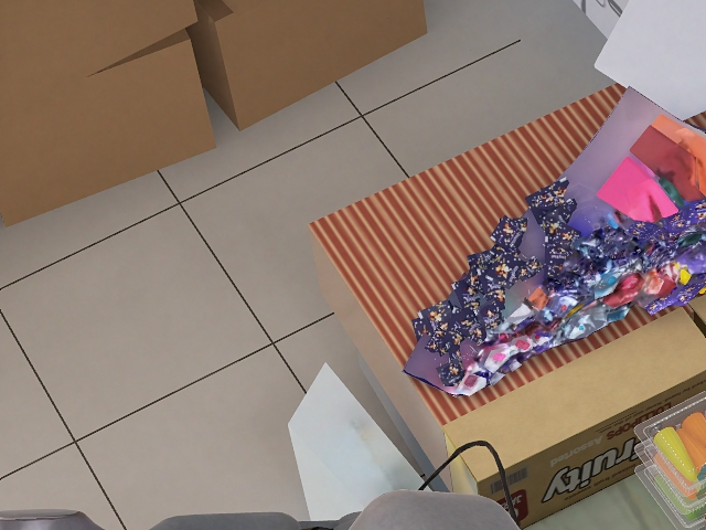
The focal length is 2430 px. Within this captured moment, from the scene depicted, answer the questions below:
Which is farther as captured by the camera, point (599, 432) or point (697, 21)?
point (697, 21)

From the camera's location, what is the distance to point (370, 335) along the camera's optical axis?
2.906 meters

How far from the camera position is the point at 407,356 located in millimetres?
2828

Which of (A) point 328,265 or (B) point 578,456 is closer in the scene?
(B) point 578,456

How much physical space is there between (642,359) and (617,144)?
261 millimetres

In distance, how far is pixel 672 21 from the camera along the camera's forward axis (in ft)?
9.952

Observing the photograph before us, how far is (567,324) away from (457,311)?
0.424ft

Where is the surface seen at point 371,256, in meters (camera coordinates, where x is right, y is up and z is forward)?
(0.022, 0.010, 2.928)

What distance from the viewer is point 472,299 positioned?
283.9cm

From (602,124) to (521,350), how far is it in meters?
0.375

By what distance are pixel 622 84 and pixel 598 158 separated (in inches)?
6.51

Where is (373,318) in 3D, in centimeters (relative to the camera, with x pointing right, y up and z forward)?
(2.4, -6.3, 286.8)

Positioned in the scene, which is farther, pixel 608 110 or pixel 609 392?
pixel 608 110

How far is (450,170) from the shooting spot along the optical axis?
2999 mm

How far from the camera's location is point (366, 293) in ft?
9.493

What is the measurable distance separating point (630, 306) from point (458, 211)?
0.265m

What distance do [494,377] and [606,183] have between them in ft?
0.852

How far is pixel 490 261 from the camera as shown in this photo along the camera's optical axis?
2.850 metres

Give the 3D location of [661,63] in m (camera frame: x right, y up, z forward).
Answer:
(0.380, 0.248, 2.990)

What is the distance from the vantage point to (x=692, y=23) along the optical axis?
3.026 metres

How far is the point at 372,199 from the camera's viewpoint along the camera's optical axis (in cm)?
298.4
